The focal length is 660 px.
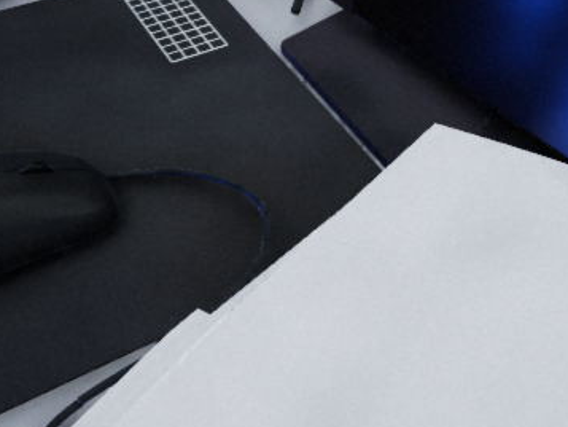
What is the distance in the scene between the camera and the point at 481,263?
0.16 meters

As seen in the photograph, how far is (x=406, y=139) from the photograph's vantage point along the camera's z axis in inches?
12.48

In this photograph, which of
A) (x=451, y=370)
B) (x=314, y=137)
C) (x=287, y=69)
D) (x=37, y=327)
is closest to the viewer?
(x=451, y=370)

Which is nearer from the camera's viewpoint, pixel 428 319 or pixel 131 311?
pixel 428 319

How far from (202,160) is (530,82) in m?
0.15

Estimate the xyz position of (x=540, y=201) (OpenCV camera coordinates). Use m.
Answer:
(0.069, -0.003, 0.172)

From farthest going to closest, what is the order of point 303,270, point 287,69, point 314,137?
1. point 287,69
2. point 314,137
3. point 303,270

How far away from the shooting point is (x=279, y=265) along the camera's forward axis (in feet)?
0.56

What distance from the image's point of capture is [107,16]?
0.39 meters

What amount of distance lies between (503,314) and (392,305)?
2.6 centimetres

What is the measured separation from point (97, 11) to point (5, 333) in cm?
21.4

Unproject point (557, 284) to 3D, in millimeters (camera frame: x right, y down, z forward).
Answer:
(66, 17, 154)

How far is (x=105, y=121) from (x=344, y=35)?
14.0 centimetres

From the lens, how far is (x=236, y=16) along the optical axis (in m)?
0.39

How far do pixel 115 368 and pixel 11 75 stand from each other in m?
0.19

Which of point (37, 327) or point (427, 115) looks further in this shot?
point (427, 115)

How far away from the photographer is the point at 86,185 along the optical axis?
27.5 centimetres

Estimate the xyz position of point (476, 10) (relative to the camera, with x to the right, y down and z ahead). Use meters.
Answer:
(0.083, -0.088, 0.283)

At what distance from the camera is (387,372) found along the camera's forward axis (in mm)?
142

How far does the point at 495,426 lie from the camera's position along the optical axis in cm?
13.2

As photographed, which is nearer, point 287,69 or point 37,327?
point 37,327

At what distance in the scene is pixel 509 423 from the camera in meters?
0.13

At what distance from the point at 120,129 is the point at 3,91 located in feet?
0.23
